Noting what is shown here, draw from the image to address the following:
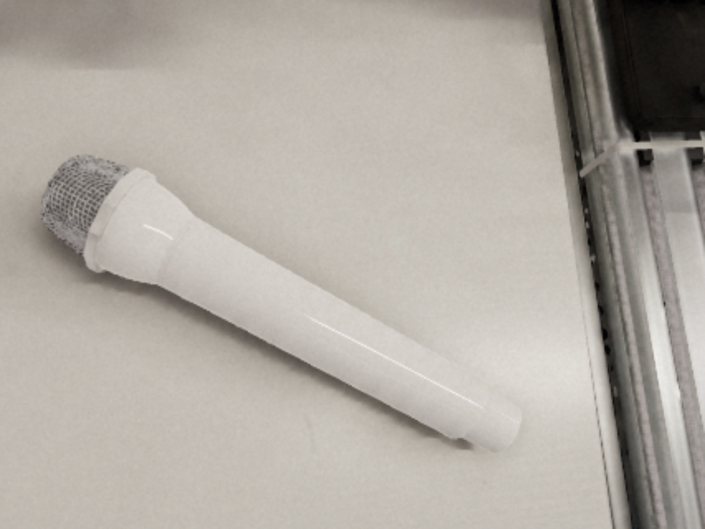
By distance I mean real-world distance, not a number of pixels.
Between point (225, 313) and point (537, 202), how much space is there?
0.596 feet

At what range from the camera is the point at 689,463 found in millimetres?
261

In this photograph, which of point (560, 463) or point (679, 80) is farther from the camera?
point (679, 80)

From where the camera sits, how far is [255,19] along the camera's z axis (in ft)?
0.958

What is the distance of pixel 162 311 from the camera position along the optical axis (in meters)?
0.242

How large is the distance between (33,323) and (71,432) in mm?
55

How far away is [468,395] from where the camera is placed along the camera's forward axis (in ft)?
0.753

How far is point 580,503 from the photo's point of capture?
0.259 m

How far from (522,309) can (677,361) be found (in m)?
0.084

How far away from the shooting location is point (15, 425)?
21.6 centimetres

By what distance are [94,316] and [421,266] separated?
0.167 m

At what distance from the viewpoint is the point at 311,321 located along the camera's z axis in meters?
0.219

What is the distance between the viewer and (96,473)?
0.716 feet

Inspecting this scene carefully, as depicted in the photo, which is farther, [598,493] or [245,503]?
[598,493]

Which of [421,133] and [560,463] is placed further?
[421,133]

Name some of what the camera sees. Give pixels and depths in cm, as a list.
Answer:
- white microphone [151,230]: 20.6 cm

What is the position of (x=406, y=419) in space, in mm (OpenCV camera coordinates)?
(25, 77, 253)

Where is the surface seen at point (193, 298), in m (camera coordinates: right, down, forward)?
(-0.071, 0.015, 0.218)
